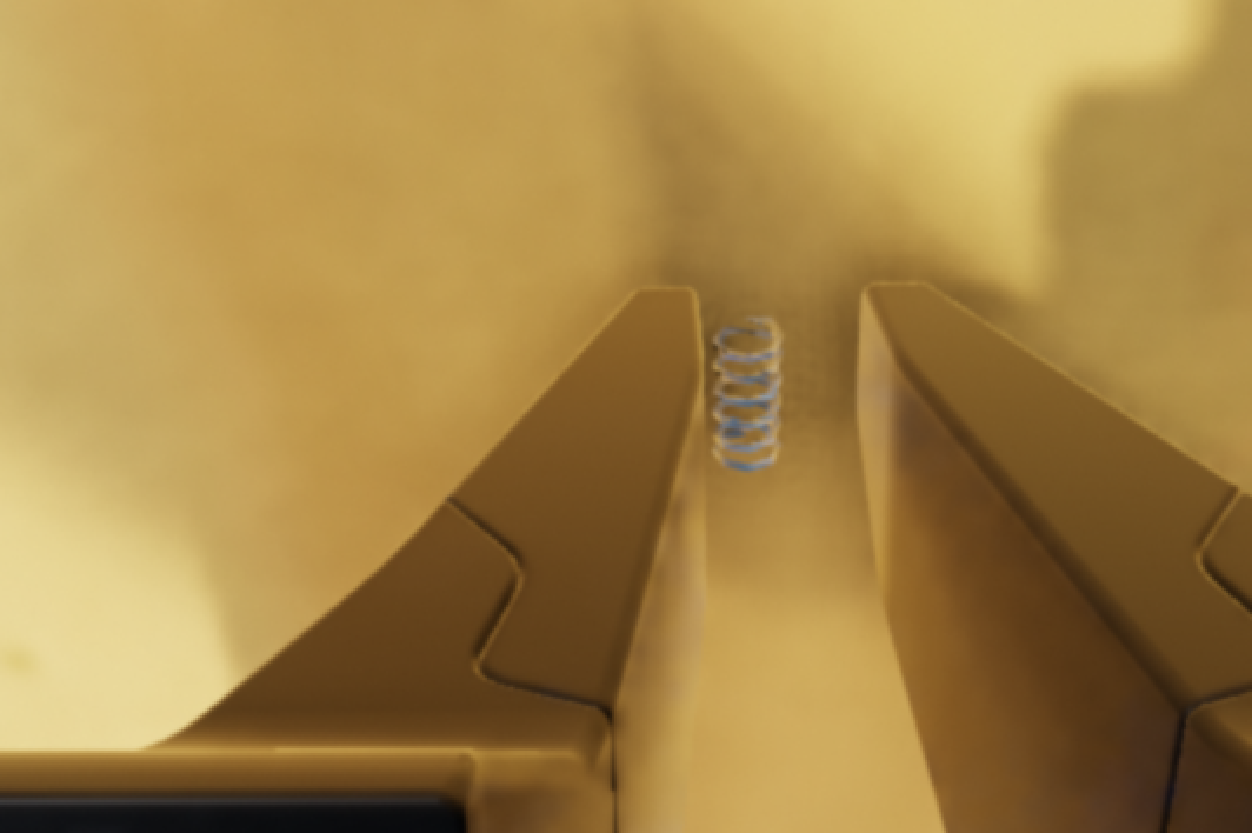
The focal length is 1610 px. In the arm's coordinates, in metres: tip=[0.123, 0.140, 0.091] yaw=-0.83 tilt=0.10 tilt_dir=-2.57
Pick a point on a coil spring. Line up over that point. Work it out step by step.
Coil spring: pixel (721, 441)
Spot straight below the gripper: (769, 295)
Gap right in the image ≈ -0.004 m
Gap up in the image ≈ -0.011 m
Image right, in the arm's axes = (cos(yaw), sin(yaw)) = (cos(-0.83), sin(-0.83)) = (0.675, -0.738)
Image up, in the arm's axes = (-sin(yaw), cos(yaw)) = (0.738, 0.675)
Move = gap right × image right + gap up × image up = -0.004 × (0.675, -0.738) + (-0.011) × (0.738, 0.675) = (-0.011, -0.004) m
New position = tip + move = (0.123, 0.140) + (-0.011, -0.004) = (0.112, 0.136) m
Distance to move = √((-0.011)² + (-0.004)²) = 0.012 m
Lined up already (within 0.02 m)? 0.012 < 0.02, so yes
